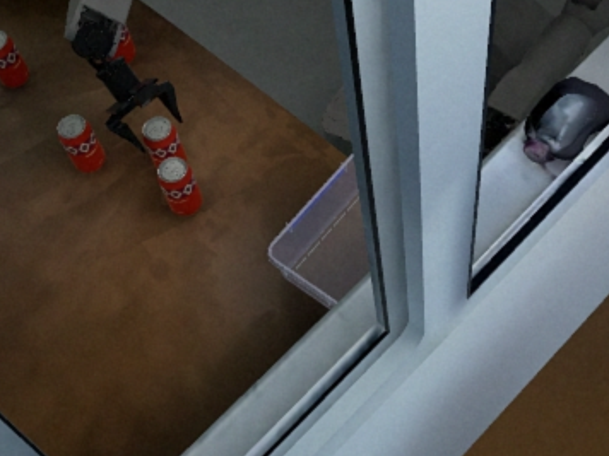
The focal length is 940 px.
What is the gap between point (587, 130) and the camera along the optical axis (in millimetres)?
1563

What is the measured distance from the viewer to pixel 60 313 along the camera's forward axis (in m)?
1.735

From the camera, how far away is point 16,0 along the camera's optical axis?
2.153 metres

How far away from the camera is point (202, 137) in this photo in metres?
1.899

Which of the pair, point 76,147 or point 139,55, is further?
point 139,55

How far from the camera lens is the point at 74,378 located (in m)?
1.667

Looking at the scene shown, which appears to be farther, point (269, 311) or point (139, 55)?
point (139, 55)

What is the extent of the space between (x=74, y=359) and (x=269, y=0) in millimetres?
1716

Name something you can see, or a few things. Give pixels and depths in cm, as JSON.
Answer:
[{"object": "red can", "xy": [173, 181], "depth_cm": 170.6}]

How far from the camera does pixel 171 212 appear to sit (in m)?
1.817

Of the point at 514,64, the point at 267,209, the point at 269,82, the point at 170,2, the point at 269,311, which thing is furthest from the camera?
the point at 170,2

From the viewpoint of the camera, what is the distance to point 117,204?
72.52 inches

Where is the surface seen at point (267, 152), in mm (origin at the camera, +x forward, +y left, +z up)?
(1862, 73, 148)

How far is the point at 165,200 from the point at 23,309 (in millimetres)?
336

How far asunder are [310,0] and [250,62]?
302mm

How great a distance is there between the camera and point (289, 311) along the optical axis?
168.4 cm

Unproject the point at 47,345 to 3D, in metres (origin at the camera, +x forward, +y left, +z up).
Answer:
(1.705, 0.467, -0.214)

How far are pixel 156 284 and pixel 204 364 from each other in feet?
0.625
